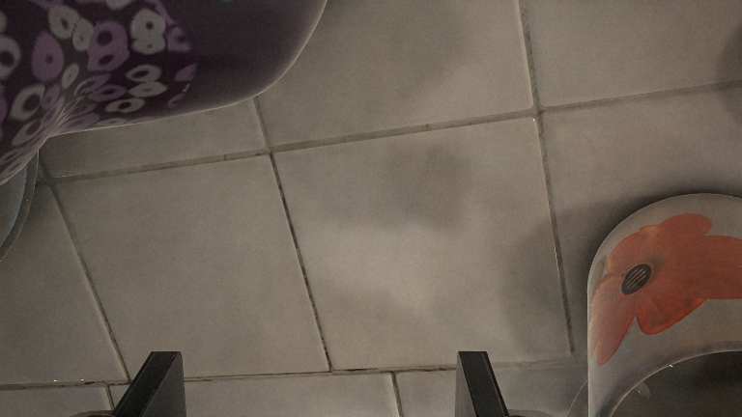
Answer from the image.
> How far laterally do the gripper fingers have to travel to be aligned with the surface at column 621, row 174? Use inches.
right: 4
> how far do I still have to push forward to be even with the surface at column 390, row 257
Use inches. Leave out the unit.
5
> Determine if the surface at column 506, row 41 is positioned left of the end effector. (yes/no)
no
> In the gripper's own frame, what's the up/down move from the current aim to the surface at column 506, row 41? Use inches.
up: 3
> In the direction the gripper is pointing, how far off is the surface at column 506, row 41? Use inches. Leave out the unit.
4
